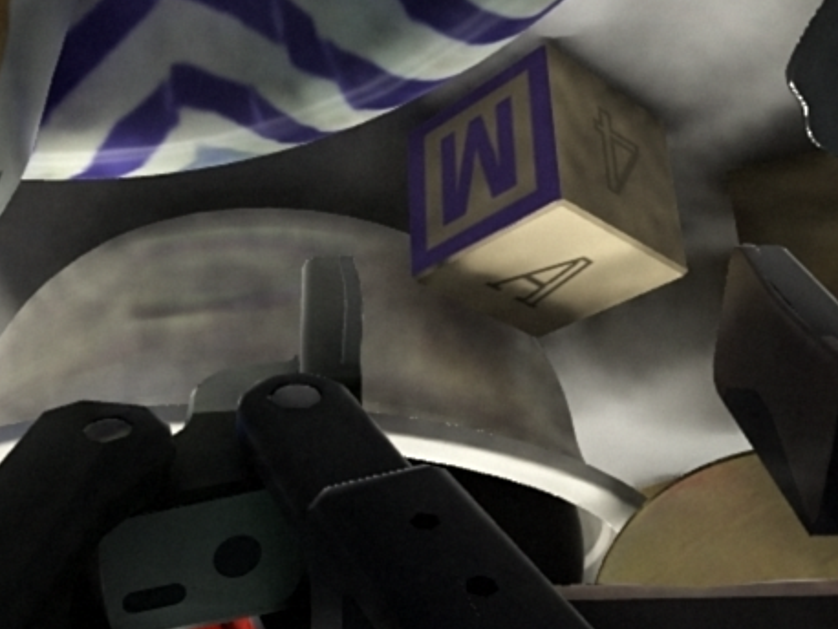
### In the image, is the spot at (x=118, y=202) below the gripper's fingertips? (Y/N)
N.

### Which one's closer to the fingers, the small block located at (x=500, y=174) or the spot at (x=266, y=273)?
The small block located at (x=500, y=174) is closer.

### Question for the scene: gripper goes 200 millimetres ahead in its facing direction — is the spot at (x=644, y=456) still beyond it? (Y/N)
N

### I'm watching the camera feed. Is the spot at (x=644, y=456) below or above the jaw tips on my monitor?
The spot at (x=644, y=456) appears below the jaw tips in the picture.

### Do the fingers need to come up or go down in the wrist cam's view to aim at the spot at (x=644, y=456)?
Shift down.

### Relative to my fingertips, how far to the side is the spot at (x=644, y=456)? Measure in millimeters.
61 millimetres to the right.

